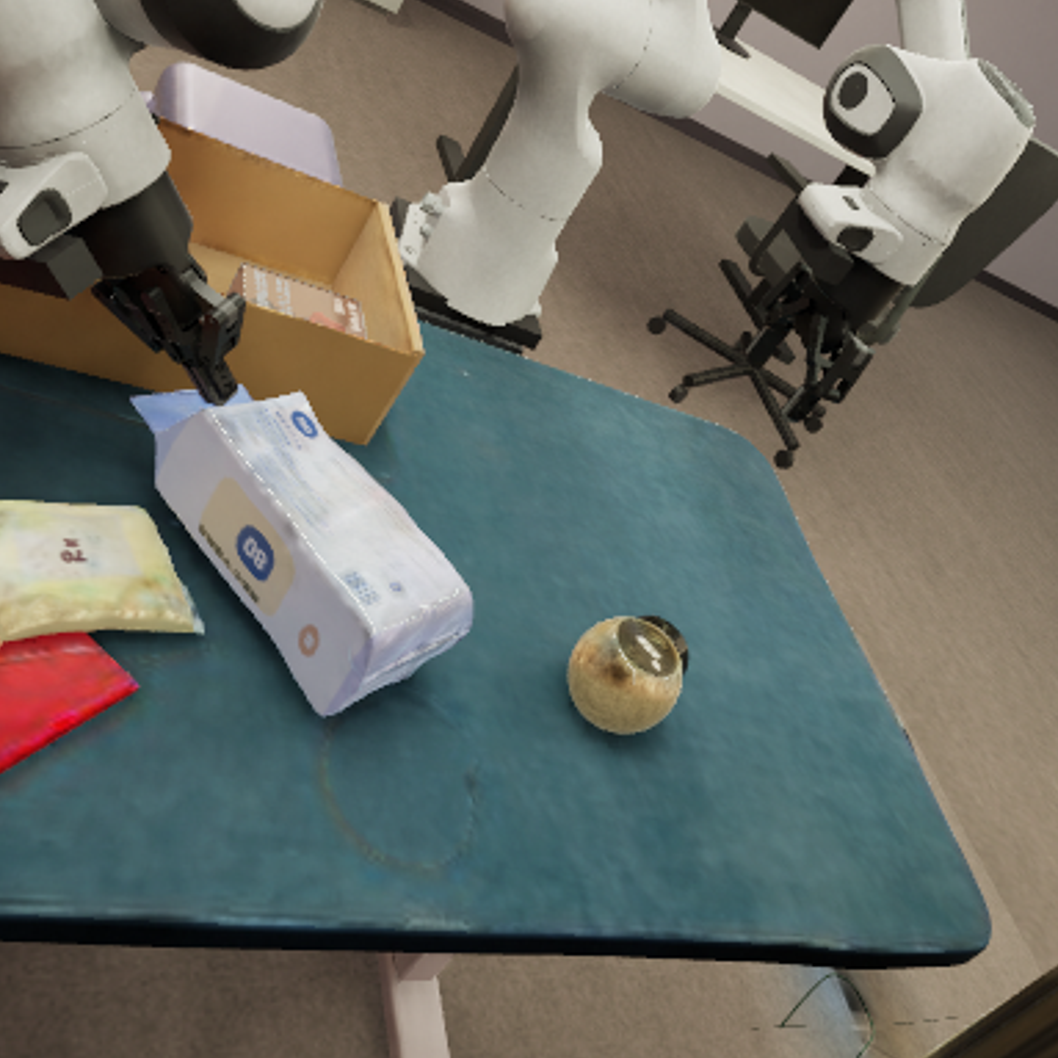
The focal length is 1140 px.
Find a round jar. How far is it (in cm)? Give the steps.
Location: (625, 678)
Opposite edges: (585, 635), (665, 715)
Apparent size = √((665 − 585)² + (715 − 635)²) = 113 px
Actual size ≈ 9.0 cm
Distance = focal length × actual size / apparent size = 1140 × 9.0 / 113 = 90.8 cm
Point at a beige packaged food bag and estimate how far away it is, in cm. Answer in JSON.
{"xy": [120, 548], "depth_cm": 74.8}
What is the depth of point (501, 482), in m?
1.103
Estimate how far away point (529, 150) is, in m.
1.201
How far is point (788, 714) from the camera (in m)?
1.082
